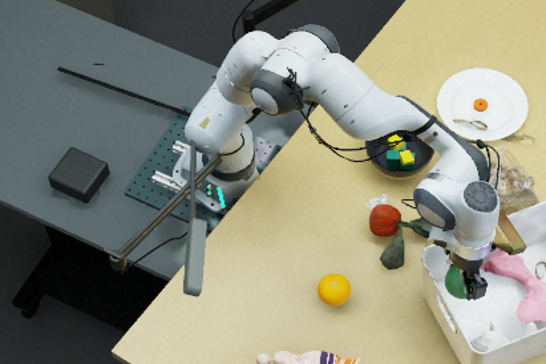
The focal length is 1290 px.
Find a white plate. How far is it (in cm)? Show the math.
Location: (462, 87)
Edges: (437, 104), (527, 104)
Apparent span = 527 - 437 = 90 px
Actual span ~ 22.5 cm
Distance from the camera = focal length * actual span / apparent span = 1290 * 22.5 / 90 = 322.5 cm
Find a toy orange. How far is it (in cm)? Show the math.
Location: (339, 294)
Edges: (317, 289), (350, 289)
Apparent span = 350 - 317 = 33 px
Actual span ~ 7.4 cm
Distance from the camera = focal length * actual span / apparent span = 1290 * 7.4 / 33 = 289.3 cm
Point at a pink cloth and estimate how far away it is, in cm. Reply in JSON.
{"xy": [538, 310], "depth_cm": 288.8}
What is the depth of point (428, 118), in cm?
262.2
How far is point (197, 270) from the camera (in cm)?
264.2
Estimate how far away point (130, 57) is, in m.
3.489
